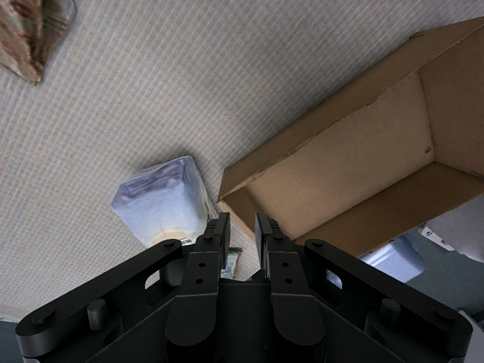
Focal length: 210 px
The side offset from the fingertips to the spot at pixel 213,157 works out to 0.05 metres left.
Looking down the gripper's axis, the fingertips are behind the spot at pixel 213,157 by 0.23 metres.
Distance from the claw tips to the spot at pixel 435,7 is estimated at 0.40 metres.
